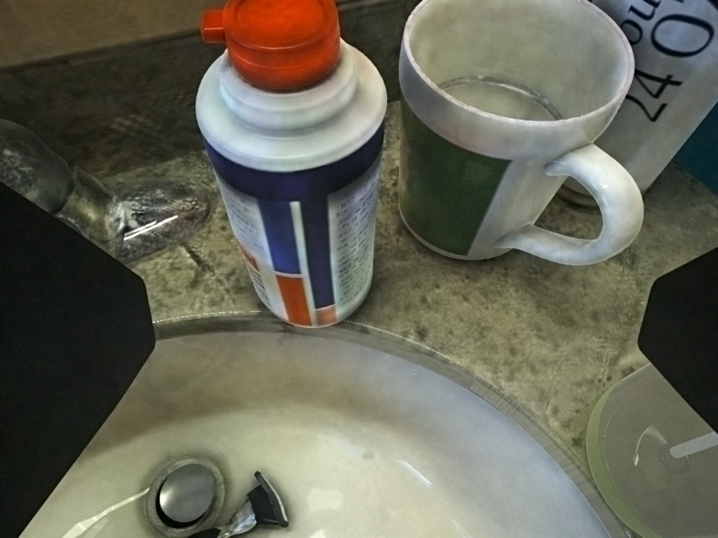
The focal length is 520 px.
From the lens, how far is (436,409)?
30.4 centimetres

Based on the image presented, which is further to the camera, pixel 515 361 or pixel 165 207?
pixel 165 207

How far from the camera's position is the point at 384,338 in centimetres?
26.0

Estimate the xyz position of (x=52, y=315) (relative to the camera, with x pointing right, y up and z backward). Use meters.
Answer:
(-0.032, -0.005, -0.054)

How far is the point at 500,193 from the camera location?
220 millimetres

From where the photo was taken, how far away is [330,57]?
5.87 inches

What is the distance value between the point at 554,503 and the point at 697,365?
23.3 centimetres

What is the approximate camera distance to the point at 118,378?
0.068m

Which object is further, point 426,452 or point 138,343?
point 426,452

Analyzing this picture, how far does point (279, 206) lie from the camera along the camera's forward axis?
0.561 feet

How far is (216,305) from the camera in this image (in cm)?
26.6

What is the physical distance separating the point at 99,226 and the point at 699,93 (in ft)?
0.938

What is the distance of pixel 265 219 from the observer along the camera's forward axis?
17.9 cm

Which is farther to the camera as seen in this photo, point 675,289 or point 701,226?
point 701,226

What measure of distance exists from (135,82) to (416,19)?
14.8 centimetres

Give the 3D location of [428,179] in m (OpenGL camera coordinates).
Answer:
(0.031, 0.041, -0.234)

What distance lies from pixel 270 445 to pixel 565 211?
0.255 meters

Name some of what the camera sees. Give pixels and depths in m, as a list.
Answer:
- red capped container [299, 222]: 0.179 m
- shaving razor [259, 501]: 0.344 m
